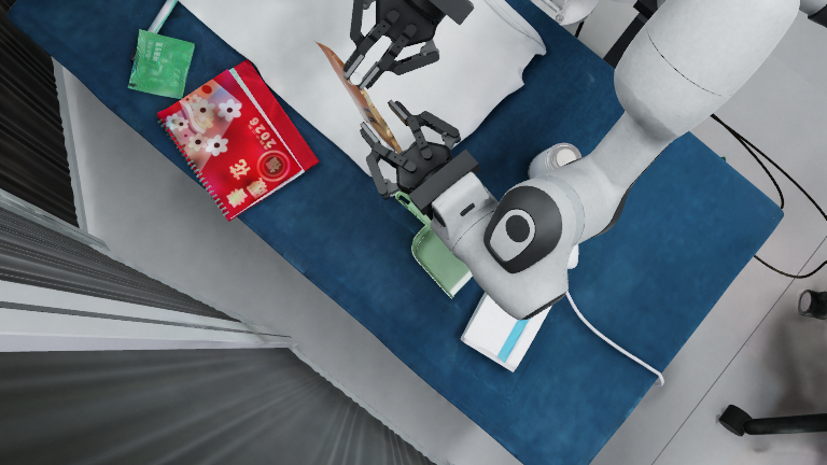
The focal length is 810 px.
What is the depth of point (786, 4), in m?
0.708
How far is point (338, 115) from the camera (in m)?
1.313
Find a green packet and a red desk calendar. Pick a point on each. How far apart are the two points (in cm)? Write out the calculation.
Green packet: pixel (153, 58), depth ~ 130.5 cm
Red desk calendar: pixel (237, 137), depth ~ 129.4 cm
Offset across the image ~ 18.9 cm
Depth offset = 130.5 - 129.4 = 1.1 cm
Straight-line distance = sqrt(offset across the image**2 + depth offset**2) = sqrt(18.9**2 + 1.1**2) = 18.9 cm
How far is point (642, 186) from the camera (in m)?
1.332
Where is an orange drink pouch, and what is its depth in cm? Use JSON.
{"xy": [337, 66], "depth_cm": 104.8}
